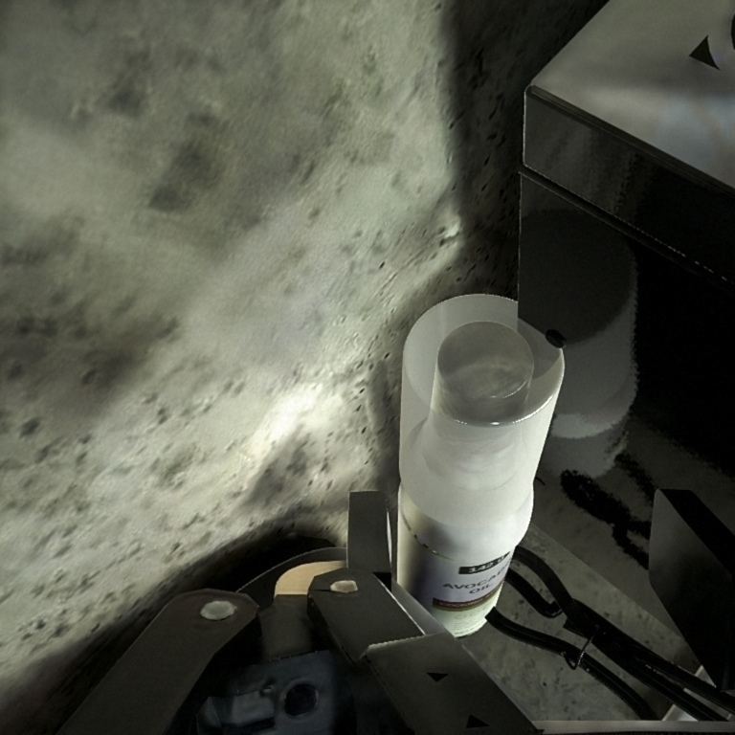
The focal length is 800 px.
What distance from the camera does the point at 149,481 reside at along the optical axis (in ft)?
0.644

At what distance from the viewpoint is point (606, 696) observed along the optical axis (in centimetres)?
45.5

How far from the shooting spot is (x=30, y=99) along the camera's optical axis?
0.114m

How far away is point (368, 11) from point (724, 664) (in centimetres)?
13.5

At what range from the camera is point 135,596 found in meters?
0.226

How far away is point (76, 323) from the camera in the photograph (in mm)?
146

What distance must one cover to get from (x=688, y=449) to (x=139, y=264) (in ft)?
0.564

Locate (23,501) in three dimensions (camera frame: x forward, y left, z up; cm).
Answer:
(16.4, 7.0, -2.8)

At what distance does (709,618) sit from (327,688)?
0.068 meters

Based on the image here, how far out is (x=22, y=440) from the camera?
0.153 meters

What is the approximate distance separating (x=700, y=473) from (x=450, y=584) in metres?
0.136

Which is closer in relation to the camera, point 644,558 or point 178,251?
point 178,251

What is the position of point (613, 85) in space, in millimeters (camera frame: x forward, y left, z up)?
(162, -50, 57)

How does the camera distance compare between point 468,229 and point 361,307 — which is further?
point 468,229

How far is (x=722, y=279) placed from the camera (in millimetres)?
171

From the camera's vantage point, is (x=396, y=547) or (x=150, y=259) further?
(x=396, y=547)

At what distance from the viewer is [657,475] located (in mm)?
272

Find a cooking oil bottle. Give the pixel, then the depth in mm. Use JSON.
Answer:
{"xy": [499, 425], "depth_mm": 237}
